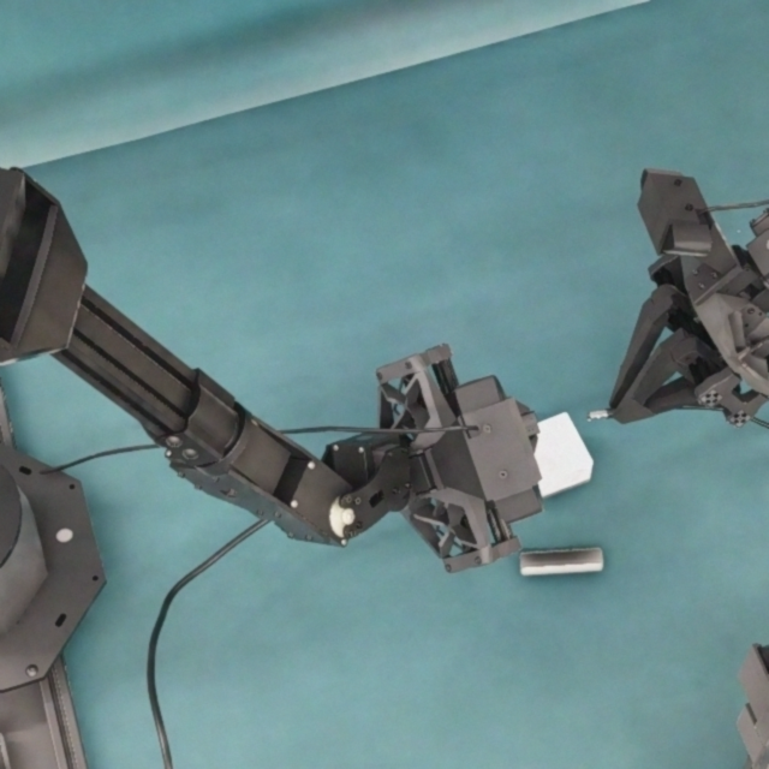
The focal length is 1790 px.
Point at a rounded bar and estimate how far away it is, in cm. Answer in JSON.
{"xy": [585, 559], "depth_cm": 129.4}
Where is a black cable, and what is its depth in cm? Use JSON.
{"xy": [226, 547], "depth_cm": 126.6}
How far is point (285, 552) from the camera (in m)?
1.32
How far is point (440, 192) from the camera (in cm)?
149.3
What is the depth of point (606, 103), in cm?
153.5
